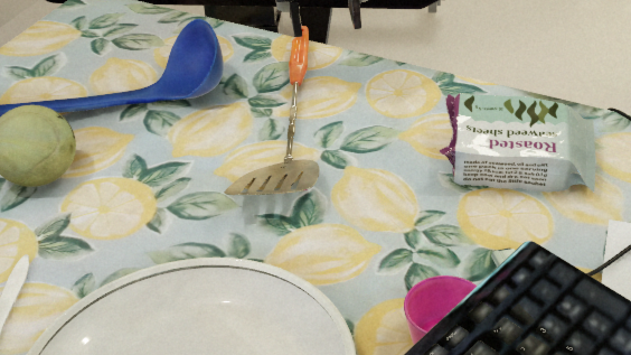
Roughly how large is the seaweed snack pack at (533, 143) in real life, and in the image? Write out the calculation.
Physical size ≈ 12.7 cm
Opposite edges: (452, 137), (595, 149)
Size in pixels = √((595 − 452)² + (149 − 137)²) = 144 px
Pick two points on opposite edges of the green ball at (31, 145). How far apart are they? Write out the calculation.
Physical size ≈ 6.7 cm
Opposite edges: (31, 104), (31, 187)
Size in pixels = 187 − 104 = 83 px
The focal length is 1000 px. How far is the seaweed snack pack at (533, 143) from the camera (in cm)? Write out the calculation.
Distance from the camera = focal length × physical size ÷ size in pixels = 1000 × 12.7 ÷ 144 = 88.2 cm
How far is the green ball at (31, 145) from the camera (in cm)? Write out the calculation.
Distance from the camera = focal length × physical size ÷ size in pixels = 1000 × 6.7 ÷ 83 = 80.7 cm
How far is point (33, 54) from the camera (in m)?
1.003
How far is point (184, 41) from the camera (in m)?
0.971
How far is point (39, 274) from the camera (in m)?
0.758
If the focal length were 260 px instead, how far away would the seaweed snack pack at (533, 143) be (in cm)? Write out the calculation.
Distance from the camera = focal length × physical size ÷ size in pixels = 260 × 12.7 ÷ 144 = 22.9 cm
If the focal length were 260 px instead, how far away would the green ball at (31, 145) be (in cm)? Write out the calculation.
Distance from the camera = focal length × physical size ÷ size in pixels = 260 × 6.7 ÷ 83 = 21.0 cm
